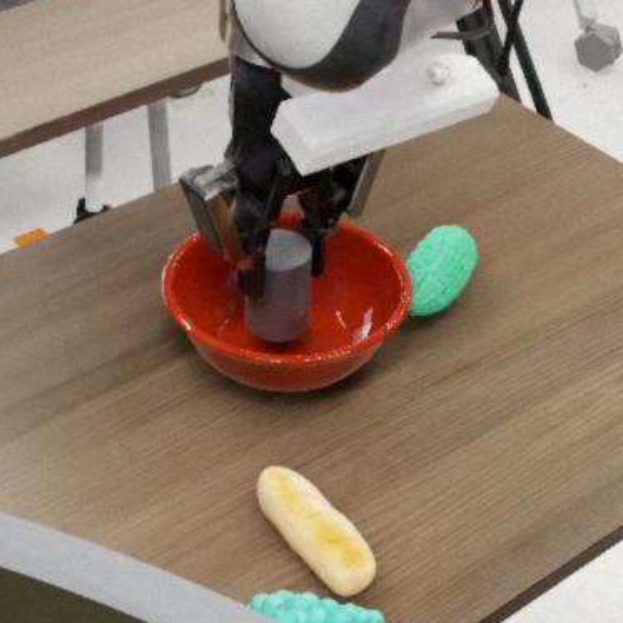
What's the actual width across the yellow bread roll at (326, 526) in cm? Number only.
3.3
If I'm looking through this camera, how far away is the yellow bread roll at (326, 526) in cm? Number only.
97.5
